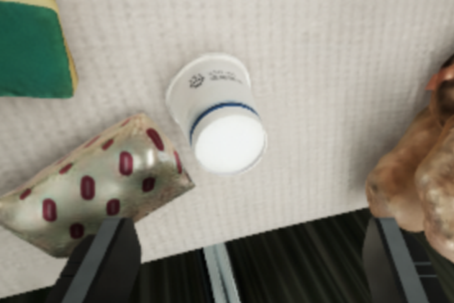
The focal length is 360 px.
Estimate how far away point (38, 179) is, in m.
0.293
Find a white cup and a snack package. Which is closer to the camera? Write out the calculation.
White cup: at (218, 99), depth ≈ 25.8 cm
Snack package: at (146, 167), depth ≈ 29.4 cm
Compare the depths: 25.8 < 29.4
Closer: white cup
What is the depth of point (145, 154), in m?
0.290
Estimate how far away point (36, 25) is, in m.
0.232
